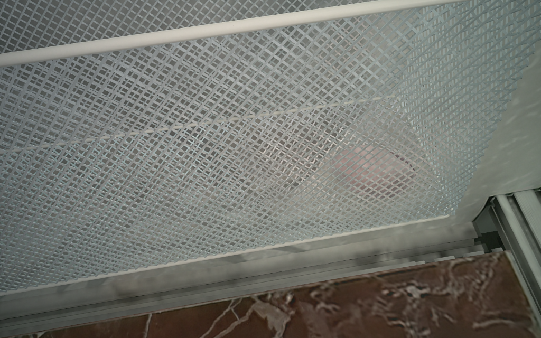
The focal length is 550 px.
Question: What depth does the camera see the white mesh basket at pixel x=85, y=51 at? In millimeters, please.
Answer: The depth is 173 mm.

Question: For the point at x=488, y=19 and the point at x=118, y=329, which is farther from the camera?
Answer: The point at x=118, y=329.

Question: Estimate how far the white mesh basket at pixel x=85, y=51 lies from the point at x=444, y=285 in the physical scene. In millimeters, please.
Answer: 427 mm or so.

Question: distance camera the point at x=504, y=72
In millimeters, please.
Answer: It's about 217 mm away.

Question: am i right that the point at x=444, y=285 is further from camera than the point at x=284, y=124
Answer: yep

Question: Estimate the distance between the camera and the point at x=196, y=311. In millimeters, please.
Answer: Depth: 506 mm.

